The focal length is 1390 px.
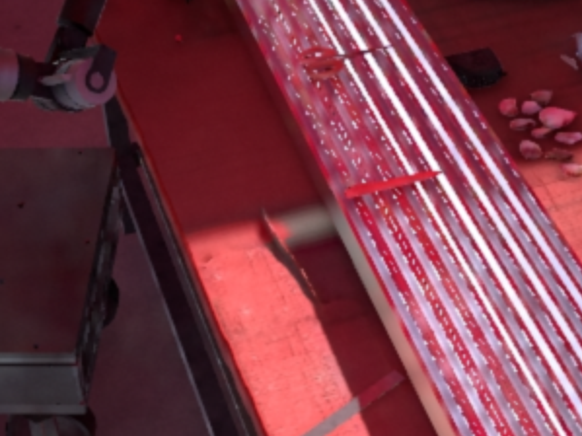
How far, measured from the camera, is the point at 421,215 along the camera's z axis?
1.708 metres

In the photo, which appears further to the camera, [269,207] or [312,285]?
[269,207]

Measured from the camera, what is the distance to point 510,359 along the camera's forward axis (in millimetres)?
1507

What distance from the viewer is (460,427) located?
57.28 inches

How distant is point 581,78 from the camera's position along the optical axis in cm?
196.8

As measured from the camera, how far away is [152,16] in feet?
7.000

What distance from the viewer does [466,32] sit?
81.37 inches

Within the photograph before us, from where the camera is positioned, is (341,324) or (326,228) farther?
(326,228)

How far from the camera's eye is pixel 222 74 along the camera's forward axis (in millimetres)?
2010

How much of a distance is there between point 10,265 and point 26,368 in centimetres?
20.7

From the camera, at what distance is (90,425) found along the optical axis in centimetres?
233.6

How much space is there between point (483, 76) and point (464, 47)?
0.359ft

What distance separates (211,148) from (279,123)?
0.347 ft

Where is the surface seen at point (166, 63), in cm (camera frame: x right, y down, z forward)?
(-18.4, -22.8, 203.8)

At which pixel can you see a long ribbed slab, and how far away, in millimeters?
[401,331], 1547 millimeters

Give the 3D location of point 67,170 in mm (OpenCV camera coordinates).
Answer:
(-394, -84, 2427)

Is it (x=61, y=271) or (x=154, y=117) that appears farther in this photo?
(x=61, y=271)

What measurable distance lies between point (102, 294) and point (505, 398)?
1.021m
